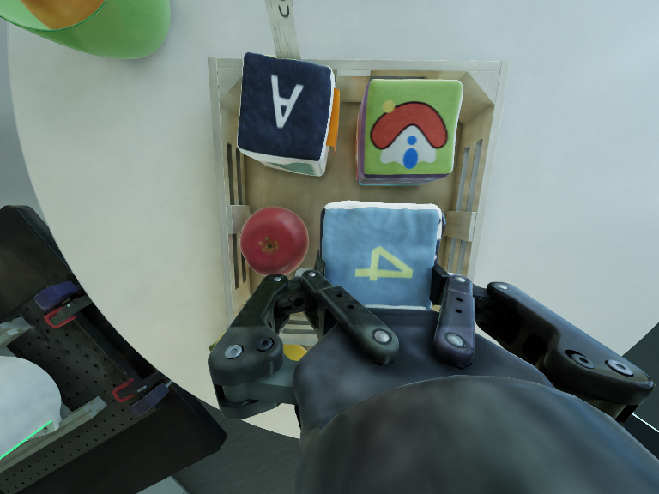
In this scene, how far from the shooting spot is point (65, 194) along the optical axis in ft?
0.92

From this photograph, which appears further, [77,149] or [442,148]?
[77,149]

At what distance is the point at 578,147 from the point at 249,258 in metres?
0.41

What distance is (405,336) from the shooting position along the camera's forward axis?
8.1 cm

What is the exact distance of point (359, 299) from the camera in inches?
5.57

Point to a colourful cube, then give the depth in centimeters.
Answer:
(412, 148), 17.6 centimeters

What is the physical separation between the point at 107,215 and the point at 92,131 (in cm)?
10.5

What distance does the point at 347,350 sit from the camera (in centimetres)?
7.4

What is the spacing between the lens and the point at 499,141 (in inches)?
9.94

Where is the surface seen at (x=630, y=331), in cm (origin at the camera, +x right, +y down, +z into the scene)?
(42.5, 11.9, 29.4)

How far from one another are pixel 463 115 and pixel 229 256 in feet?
1.00

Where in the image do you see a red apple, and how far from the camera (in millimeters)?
(272, 252), 208 millimeters

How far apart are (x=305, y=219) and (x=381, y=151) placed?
0.13 m

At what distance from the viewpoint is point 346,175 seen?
259 millimetres

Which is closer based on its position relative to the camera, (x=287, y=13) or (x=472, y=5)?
(x=287, y=13)

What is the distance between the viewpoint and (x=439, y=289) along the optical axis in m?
0.13

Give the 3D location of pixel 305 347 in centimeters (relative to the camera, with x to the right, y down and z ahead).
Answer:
(-3.6, 15.2, 31.3)

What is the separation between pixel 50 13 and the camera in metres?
0.18

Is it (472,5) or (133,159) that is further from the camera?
(133,159)
